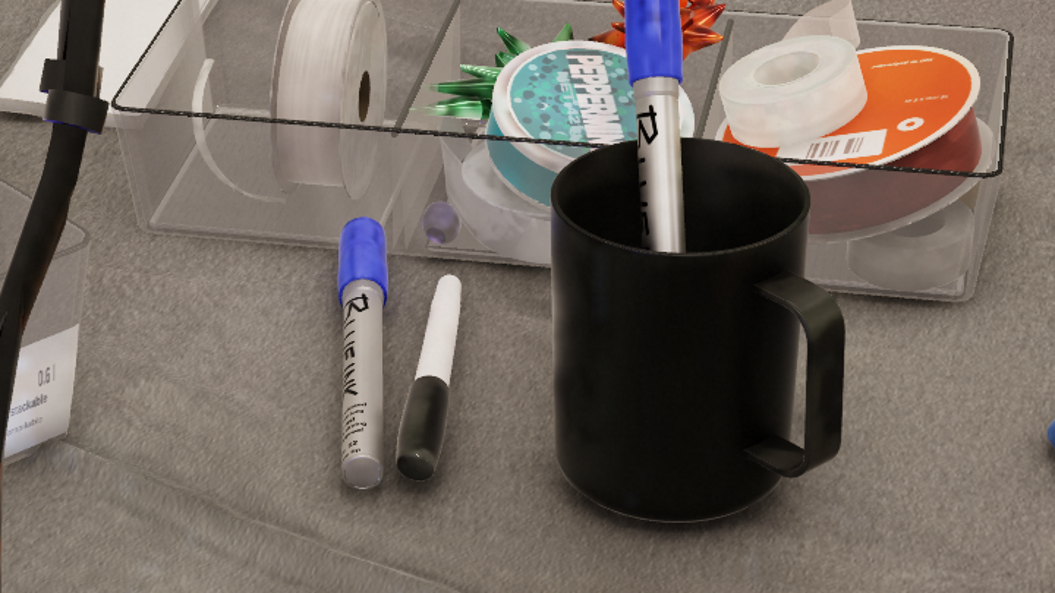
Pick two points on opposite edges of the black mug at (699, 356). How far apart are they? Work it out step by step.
Actual size ≈ 12.7 cm
Edges: (695, 137), (702, 520)
Apparent size = √((702 − 695)² + (520 − 137)²) = 383 px
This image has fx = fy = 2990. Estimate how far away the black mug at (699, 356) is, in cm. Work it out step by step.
Distance = focal length × actual size ÷ apparent size = 2990 × 12.7 ÷ 383 = 99.1 cm
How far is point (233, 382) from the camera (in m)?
1.060
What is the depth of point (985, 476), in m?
1.003
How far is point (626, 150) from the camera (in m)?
0.984
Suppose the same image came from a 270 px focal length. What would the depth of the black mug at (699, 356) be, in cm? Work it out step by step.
Distance = focal length × actual size ÷ apparent size = 270 × 12.7 ÷ 383 = 9.0 cm
